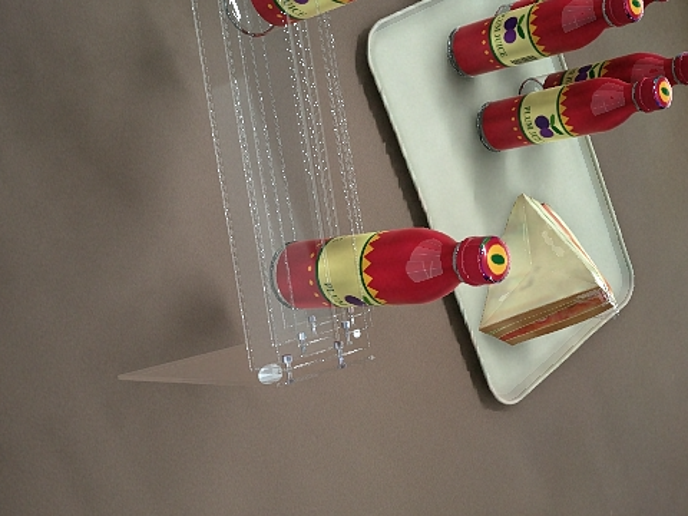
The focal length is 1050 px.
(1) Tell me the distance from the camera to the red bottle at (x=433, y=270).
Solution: around 624 mm
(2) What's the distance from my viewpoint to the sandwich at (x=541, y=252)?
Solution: around 969 mm
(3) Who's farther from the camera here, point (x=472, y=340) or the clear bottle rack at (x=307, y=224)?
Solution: point (x=472, y=340)
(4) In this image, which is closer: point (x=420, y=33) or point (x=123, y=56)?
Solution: point (x=123, y=56)
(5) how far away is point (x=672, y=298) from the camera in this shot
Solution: around 1214 mm
